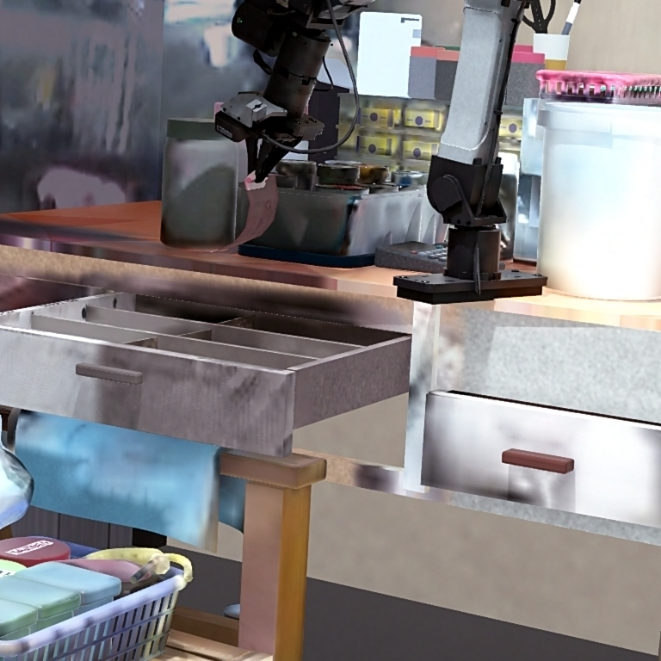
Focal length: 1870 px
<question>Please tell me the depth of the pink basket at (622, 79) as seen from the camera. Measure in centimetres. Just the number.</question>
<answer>247</answer>
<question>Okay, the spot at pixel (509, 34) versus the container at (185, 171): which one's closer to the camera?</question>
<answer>spot at pixel (509, 34)</answer>
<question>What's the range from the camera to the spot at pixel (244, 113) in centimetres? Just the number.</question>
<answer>228</answer>
